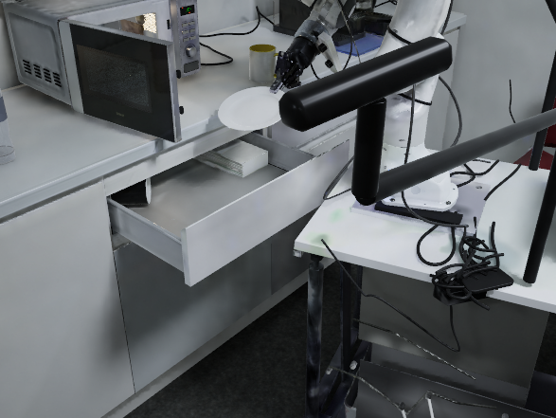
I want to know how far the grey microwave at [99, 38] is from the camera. 1.50 m
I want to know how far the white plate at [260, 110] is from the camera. 1.62 m
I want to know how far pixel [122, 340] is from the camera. 1.72 m
